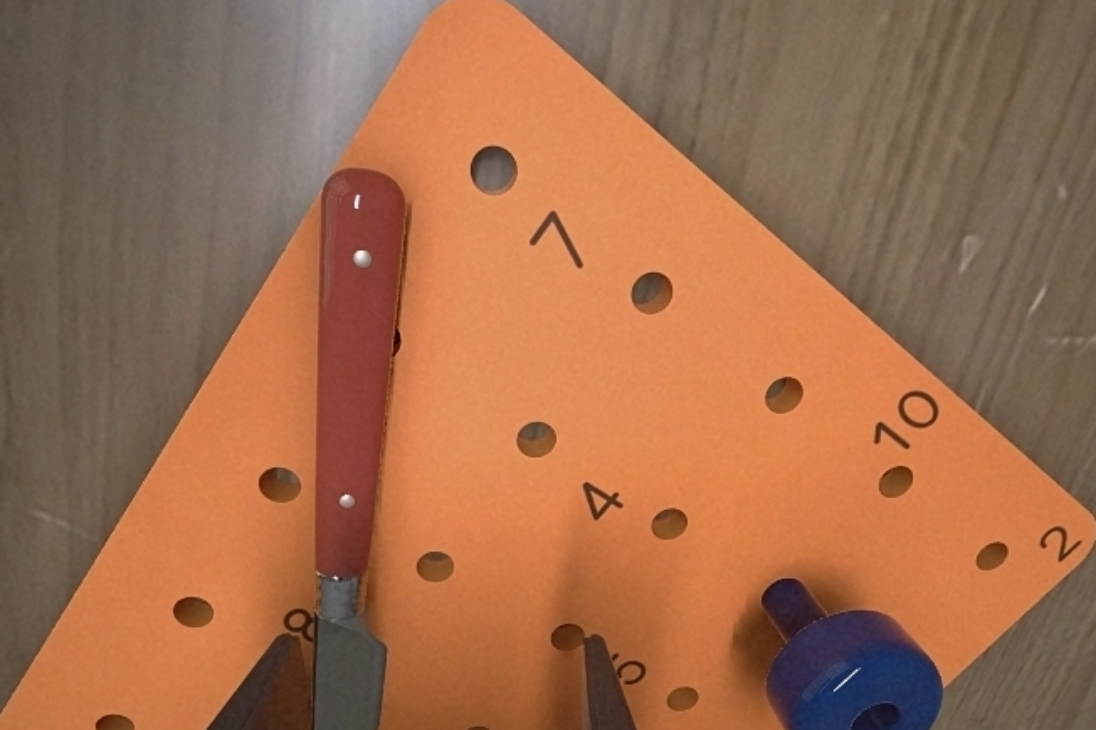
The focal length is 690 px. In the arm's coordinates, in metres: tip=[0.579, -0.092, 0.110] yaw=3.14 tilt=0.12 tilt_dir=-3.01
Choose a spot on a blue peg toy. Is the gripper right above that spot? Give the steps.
Blue peg toy: at (888, 687)
Going straight down, the gripper lands at: (447, 487)
Gap right in the picture ≈ 0.085 m
Gap up in the picture ≈ -0.028 m
Picture right, in the arm's axes = (cos(yaw), sin(yaw)) = (cos(3.14), sin(3.14)) = (-1.000, 0.002)
Picture up, in the arm's axes = (-sin(yaw), cos(yaw)) = (-0.002, -1.000)
Move = gap right * picture right + gap up * picture up = 0.085 * (-1.000, 0.002) + (-0.028) * (-0.002, -1.000) = (-0.085, 0.028) m
New position = tip + move = (0.579, -0.092) + (-0.085, 0.028) = (0.494, -0.064) m
Distance to move = sqrt((-0.085)^2 + 0.028^2) = 0.089 m
Lined up (within 0.02 m)? 0.089 >= 0.02, so no
